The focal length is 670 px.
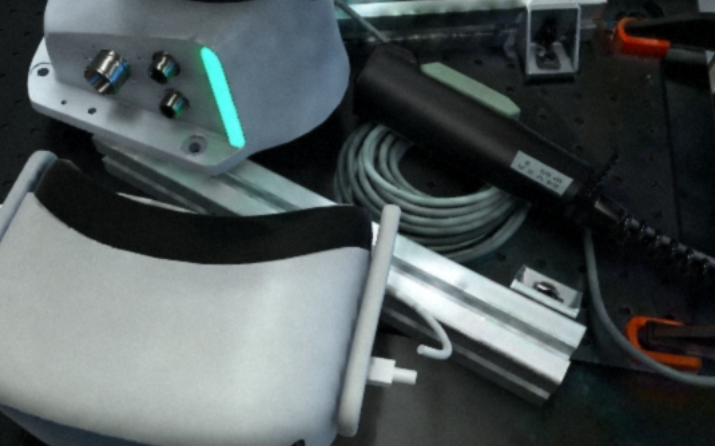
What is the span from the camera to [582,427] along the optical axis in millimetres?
392

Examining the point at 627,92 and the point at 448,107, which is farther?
the point at 627,92

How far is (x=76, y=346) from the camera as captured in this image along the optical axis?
25.5 centimetres

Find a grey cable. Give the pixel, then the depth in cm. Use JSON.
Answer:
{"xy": [670, 374], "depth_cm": 35.5}

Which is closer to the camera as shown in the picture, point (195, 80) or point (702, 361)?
point (195, 80)

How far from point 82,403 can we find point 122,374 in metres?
0.018

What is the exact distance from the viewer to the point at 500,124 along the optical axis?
0.440 metres

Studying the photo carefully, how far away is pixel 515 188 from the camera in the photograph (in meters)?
0.432

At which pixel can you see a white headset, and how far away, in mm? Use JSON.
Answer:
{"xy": [229, 397], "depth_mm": 248}

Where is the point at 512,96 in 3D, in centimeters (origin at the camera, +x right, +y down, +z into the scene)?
(11.7, -9.6, 52.1)

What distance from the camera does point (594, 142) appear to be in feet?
1.635

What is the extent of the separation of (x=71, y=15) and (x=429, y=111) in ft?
0.760

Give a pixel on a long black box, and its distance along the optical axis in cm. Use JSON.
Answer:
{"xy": [452, 126], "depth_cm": 43.9}

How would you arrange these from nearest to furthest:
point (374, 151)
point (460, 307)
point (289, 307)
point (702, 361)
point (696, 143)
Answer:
point (289, 307) → point (460, 307) → point (702, 361) → point (374, 151) → point (696, 143)

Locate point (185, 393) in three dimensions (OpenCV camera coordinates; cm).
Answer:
(-6.5, 6.5, 24.7)

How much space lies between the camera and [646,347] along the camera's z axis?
0.412 metres

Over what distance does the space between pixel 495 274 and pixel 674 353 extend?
0.366 ft

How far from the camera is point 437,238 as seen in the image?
17.03 inches

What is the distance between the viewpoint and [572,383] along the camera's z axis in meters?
0.406

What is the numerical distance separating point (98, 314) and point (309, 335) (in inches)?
3.41
